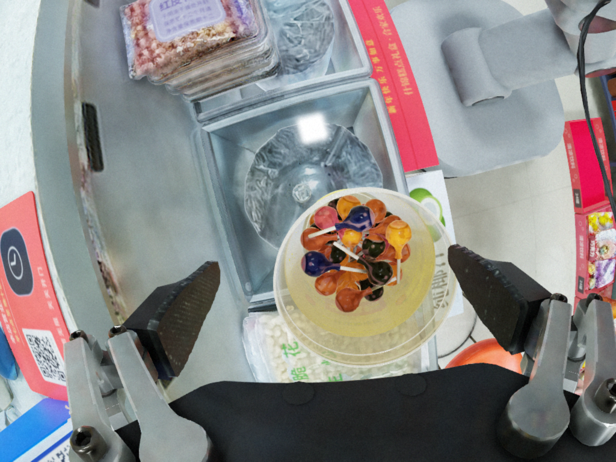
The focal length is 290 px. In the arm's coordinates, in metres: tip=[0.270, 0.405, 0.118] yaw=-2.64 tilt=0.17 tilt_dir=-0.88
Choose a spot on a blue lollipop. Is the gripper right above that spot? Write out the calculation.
Blue lollipop: pixel (313, 261)
Going straight down, the gripper lands at: (330, 218)
Error right in the picture ≈ -0.019 m
Error up in the picture ≈ -0.036 m
Picture right, in the arm's axes = (cos(yaw), sin(yaw)) = (cos(-2.64), sin(-2.64)) = (-0.877, -0.481)
Picture up, in the arm's axes = (-sin(yaw), cos(yaw)) = (0.481, -0.877)
Move = error right × picture right + error up × picture up = -0.019 × (-0.877, -0.481) + (-0.036) × (0.481, -0.877) = (-0.001, 0.041) m
New position = tip + move = (0.270, 0.405) + (-0.001, 0.041) = (0.269, 0.446) m
Length of the move = √((-0.001)² + 0.041²) = 0.041 m
Lined up (within 0.02 m)? 0.041 ≥ 0.02, so no
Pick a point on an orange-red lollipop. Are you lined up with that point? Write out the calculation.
Orange-red lollipop: pixel (350, 302)
Going straight down, the gripper lands at: (330, 218)
Error right in the picture ≈ 0.014 m
Error up in the picture ≈ -0.080 m
Picture right, in the arm's axes = (cos(yaw), sin(yaw)) = (cos(-2.64), sin(-2.64)) = (-0.877, -0.481)
Picture up, in the arm's axes = (-sin(yaw), cos(yaw)) = (0.481, -0.877)
Move = error right × picture right + error up × picture up = 0.014 × (-0.877, -0.481) + (-0.080) × (0.481, -0.877) = (-0.051, 0.063) m
New position = tip + move = (0.270, 0.405) + (-0.051, 0.063) = (0.219, 0.468) m
Length of the move = √((-0.051)² + 0.063²) = 0.081 m
Lined up (within 0.02 m)? 0.081 ≥ 0.02, so no
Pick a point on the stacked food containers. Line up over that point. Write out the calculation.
Stacked food containers: pixel (192, 68)
Going straight down, the gripper lands at: (330, 218)
Error right in the picture ≈ -0.140 m
Error up in the picture ≈ 0.181 m
Picture right, in the arm's axes = (cos(yaw), sin(yaw)) = (cos(-2.64), sin(-2.64)) = (-0.877, -0.481)
Picture up, in the arm's axes = (-sin(yaw), cos(yaw)) = (0.481, -0.877)
Move = error right × picture right + error up × picture up = -0.140 × (-0.877, -0.481) + 0.181 × (0.481, -0.877) = (0.210, -0.091) m
New position = tip + move = (0.270, 0.405) + (0.210, -0.091) = (0.480, 0.314) m
Length of the move = √(0.210² + (-0.091)²) = 0.229 m
Already lined up (within 0.02 m)? 0.229 ≥ 0.02, so no
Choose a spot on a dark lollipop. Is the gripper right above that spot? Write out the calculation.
Dark lollipop: pixel (378, 270)
Going straight down, the gripper lands at: (330, 218)
Error right in the picture ≈ 0.042 m
Error up in the picture ≈ -0.049 m
Picture right, in the arm's axes = (cos(yaw), sin(yaw)) = (cos(-2.64), sin(-2.64)) = (-0.877, -0.481)
Picture up, in the arm's axes = (-sin(yaw), cos(yaw)) = (0.481, -0.877)
Move = error right × picture right + error up × picture up = 0.042 × (-0.877, -0.481) + (-0.049) × (0.481, -0.877) = (-0.060, 0.023) m
New position = tip + move = (0.270, 0.405) + (-0.060, 0.023) = (0.210, 0.428) m
Length of the move = √((-0.060)² + 0.023²) = 0.064 m
Lined up (within 0.02 m)? 0.064 ≥ 0.02, so no
